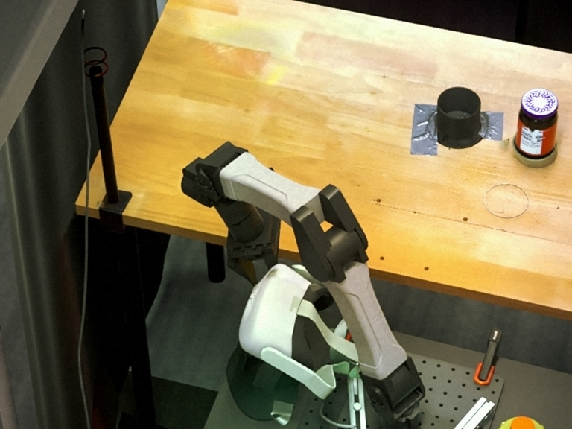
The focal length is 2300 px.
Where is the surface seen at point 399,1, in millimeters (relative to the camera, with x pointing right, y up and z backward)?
(234, 438, -4731)

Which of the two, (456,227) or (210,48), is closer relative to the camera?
(456,227)

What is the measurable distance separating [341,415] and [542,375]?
35.8 cm

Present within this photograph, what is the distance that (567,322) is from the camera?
4999 millimetres

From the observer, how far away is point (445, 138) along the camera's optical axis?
418.8 cm

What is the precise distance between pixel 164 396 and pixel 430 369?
3.738 ft

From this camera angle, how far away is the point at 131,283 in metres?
4.34

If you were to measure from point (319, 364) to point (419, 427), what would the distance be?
0.23 m

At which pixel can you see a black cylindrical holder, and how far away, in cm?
[449, 111], 423.4 cm

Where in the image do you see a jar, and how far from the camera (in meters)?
(527,139), 4.110 meters

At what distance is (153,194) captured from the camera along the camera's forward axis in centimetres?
412.7

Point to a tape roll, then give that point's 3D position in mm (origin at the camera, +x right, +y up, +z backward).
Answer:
(539, 164), at (457, 91, -4142)

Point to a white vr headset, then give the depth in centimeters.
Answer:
[287, 308], 371.1 centimeters

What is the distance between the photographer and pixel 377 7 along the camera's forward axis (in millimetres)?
4767

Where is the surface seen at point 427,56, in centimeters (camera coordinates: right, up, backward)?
(26.8, 29.8, -433.2)

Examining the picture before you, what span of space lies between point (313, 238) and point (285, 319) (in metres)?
0.22

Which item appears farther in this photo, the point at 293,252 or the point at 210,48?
the point at 210,48

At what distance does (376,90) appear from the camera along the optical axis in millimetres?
4279

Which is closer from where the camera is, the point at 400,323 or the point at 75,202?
the point at 75,202

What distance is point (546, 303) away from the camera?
12.987ft

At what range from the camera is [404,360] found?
3678 mm
